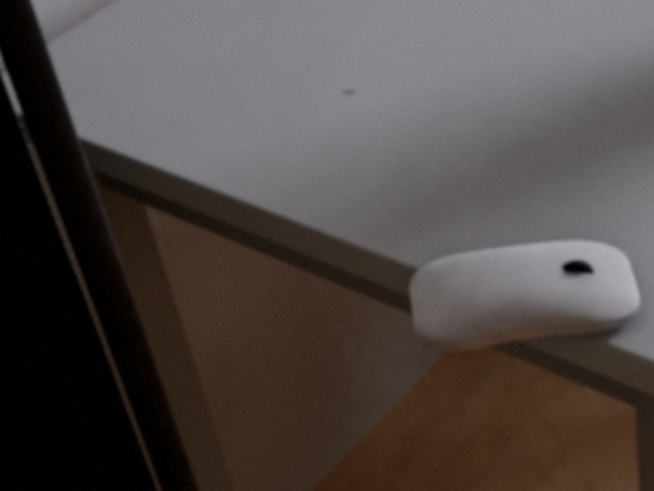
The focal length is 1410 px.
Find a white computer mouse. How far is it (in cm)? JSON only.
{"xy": [528, 301], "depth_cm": 63.9}
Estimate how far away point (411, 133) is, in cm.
78.7
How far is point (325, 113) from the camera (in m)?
0.81
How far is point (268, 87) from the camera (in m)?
0.84
